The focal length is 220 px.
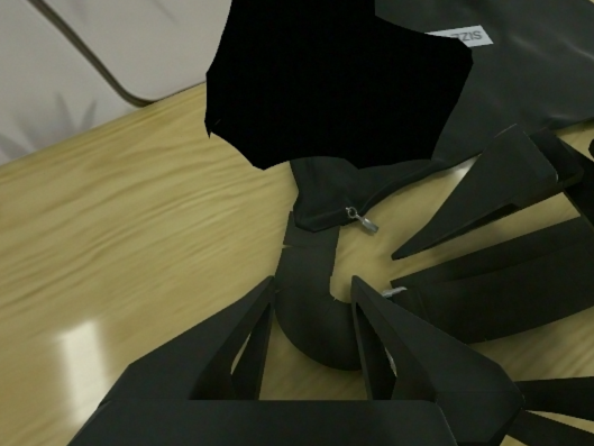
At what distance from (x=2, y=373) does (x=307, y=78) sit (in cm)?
24.0

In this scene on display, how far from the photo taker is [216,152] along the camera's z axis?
195 mm

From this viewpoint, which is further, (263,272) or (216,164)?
(216,164)

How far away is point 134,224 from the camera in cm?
17.5

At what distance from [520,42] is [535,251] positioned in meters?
0.208

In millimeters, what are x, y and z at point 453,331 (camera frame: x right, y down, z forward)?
(97, 67, 128)

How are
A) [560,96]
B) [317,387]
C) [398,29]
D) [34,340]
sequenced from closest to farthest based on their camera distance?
[398,29] → [317,387] → [34,340] → [560,96]

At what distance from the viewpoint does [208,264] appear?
0.160m

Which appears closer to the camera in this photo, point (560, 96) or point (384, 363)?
point (384, 363)

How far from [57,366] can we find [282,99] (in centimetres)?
21.3

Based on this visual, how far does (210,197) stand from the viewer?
179 mm

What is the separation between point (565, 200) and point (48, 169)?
41.9cm

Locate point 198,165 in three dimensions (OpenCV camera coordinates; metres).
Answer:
(-0.081, -0.048, 0.191)

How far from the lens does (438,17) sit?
0.711 ft

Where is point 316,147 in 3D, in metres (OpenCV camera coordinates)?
(0.002, -0.006, 0.017)

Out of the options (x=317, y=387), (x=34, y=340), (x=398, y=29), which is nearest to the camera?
(x=398, y=29)

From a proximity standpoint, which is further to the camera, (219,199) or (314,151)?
(219,199)

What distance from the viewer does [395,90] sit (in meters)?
0.015

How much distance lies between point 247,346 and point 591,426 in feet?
0.648

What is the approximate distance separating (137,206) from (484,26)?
366mm

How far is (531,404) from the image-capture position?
0.279 feet

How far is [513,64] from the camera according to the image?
0.190 meters

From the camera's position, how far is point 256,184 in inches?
7.12
